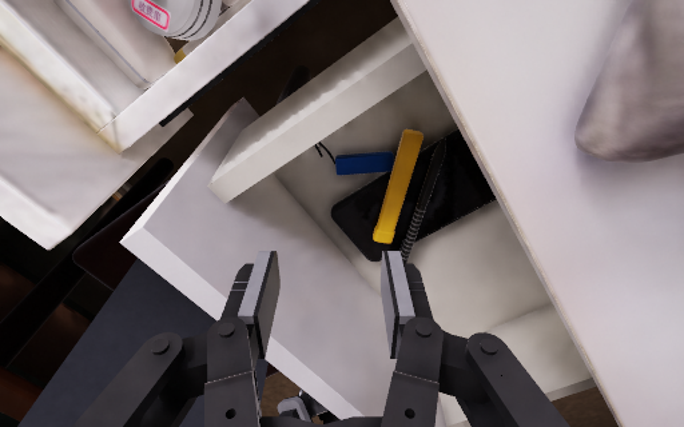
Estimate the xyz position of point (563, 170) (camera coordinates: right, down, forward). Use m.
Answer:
(0.066, -0.013, 0.114)

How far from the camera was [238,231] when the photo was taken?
245mm

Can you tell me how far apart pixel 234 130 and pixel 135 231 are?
0.153 meters

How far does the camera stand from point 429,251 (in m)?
0.380

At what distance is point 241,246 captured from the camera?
23.9 cm

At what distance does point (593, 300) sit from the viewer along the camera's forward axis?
0.469 ft

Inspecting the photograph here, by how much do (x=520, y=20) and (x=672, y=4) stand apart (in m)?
0.029

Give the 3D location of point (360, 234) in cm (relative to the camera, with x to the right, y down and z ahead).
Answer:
(1.7, 1.9, 35.6)

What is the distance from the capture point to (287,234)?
301 mm

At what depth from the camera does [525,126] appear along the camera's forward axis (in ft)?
0.349

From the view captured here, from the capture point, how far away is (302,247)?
0.312 m

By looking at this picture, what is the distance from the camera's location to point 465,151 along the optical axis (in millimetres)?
311

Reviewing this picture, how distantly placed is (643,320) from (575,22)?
0.398ft

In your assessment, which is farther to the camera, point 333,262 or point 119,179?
point 333,262

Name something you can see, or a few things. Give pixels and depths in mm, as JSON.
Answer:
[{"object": "blue usb stick", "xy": [388, 163], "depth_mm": 318}, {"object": "black pen", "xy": [441, 154], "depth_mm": 303}]

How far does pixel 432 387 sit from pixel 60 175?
197mm

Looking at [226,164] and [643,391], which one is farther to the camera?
[226,164]

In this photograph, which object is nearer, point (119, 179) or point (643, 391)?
point (643, 391)
